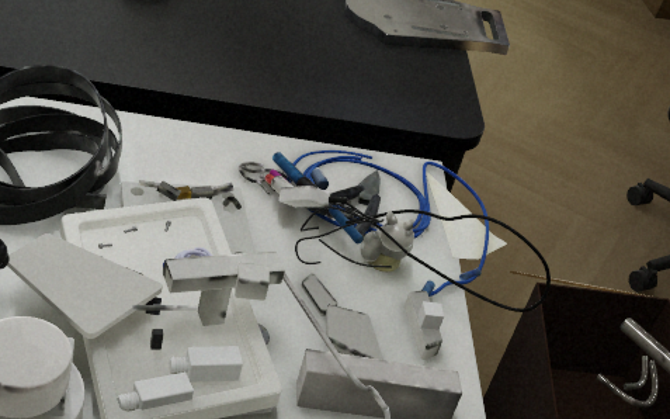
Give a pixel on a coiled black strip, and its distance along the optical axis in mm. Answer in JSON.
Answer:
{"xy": [77, 187], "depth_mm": 1389}

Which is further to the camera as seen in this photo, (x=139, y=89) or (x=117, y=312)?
(x=139, y=89)

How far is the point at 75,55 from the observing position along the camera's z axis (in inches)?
65.77

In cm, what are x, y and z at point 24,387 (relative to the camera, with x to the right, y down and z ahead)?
(-29.8, 17.0, 104.6)

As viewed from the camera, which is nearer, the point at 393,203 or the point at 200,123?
the point at 393,203

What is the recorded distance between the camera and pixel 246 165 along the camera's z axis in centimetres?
158.5

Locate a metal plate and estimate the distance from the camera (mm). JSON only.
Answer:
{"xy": [424, 24], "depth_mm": 1943}

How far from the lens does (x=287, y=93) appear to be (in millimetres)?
1715

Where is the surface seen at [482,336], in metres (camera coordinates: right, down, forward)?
(0.329, 0.284, 2.496)

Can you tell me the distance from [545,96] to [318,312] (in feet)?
7.104

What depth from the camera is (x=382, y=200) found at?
5.238 feet

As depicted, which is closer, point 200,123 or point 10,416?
point 10,416

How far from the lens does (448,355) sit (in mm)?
1377

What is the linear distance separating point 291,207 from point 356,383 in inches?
15.79

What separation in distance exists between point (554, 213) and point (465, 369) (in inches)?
64.12

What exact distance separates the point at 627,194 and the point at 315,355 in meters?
1.985

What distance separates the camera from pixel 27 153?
1.502 metres

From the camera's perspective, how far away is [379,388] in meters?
1.240

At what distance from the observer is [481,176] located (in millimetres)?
2989
